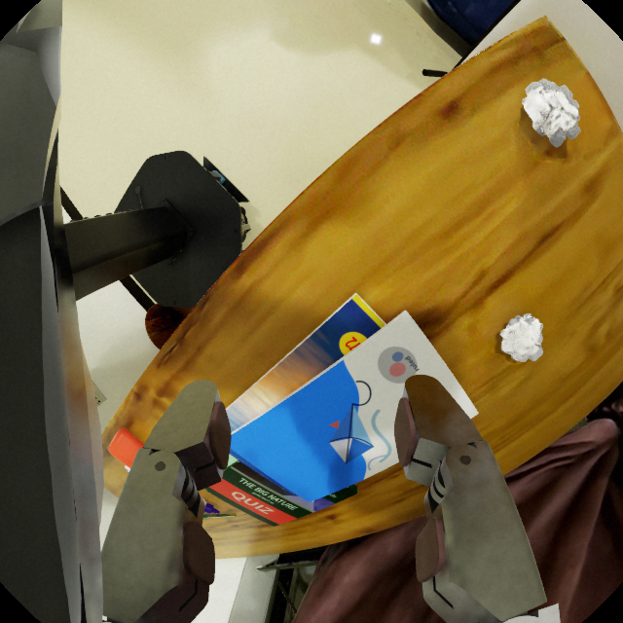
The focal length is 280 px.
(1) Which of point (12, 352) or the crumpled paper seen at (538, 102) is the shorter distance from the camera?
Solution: Point (12, 352)
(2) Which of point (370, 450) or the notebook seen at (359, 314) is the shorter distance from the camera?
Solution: The notebook seen at (359, 314)
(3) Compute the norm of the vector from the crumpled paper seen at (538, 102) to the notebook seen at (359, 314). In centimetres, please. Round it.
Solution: 28 centimetres
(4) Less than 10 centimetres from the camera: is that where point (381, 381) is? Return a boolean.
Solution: False
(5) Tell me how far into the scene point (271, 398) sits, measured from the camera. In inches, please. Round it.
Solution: 13 inches
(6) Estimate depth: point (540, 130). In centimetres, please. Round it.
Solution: 17 centimetres
